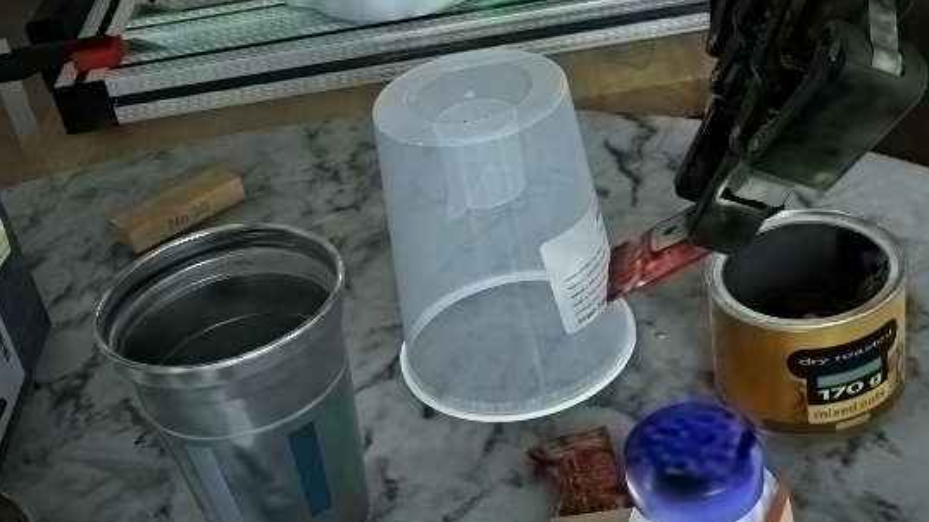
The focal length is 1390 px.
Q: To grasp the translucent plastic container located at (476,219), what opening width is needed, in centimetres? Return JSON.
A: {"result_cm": 9.5}
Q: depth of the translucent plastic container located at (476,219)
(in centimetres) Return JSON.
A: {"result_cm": 58.2}
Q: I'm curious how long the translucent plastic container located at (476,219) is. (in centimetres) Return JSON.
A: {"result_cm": 16.7}
